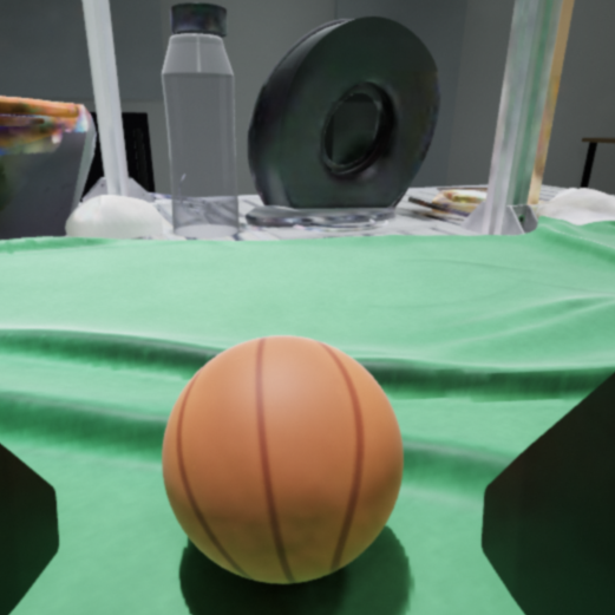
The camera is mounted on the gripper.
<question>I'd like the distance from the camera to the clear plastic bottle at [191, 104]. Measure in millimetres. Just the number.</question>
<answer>506</answer>
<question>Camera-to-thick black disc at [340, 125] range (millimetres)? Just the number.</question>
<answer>675</answer>
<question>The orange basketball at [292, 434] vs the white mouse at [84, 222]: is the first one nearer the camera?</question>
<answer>Yes.</answer>
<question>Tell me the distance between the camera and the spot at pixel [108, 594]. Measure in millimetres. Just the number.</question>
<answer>125</answer>
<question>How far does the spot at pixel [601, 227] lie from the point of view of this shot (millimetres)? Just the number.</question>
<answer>561</answer>
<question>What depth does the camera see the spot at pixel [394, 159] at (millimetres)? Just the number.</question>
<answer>641</answer>
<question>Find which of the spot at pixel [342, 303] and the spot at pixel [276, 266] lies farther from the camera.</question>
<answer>spot at pixel [276, 266]</answer>
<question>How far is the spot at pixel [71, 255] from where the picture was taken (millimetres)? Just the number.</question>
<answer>437</answer>
